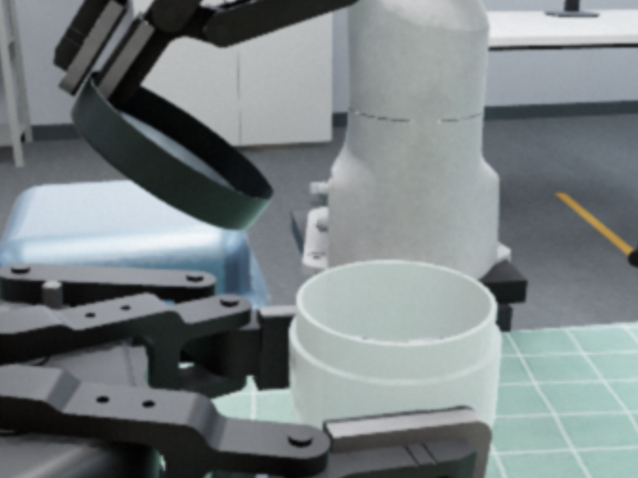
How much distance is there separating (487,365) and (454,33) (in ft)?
1.502

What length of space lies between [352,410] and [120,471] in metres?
0.051

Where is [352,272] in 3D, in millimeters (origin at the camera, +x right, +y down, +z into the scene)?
(9, 9, 218)

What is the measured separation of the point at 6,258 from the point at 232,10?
499 mm

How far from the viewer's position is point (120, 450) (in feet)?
0.528

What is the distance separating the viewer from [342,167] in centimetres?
67.4

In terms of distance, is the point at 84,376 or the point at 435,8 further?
the point at 435,8

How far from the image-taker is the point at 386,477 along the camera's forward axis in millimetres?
166

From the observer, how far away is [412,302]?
222 millimetres

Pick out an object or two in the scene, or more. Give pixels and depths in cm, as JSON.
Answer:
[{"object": "black round tray", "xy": [185, 184], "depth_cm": 28.5}, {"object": "small open jar", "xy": [325, 376], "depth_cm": 18.4}]

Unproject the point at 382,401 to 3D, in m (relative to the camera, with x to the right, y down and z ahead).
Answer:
(0.014, 0.035, 0.179)

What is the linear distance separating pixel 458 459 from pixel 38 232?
0.643 meters

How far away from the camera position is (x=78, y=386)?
0.544 feet

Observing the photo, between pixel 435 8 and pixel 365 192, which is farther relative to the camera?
pixel 365 192

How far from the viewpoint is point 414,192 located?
640 millimetres

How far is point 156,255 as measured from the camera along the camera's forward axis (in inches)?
29.25

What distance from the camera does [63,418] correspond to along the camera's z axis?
6.18 inches

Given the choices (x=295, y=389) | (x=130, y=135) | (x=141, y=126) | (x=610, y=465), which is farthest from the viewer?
(x=610, y=465)
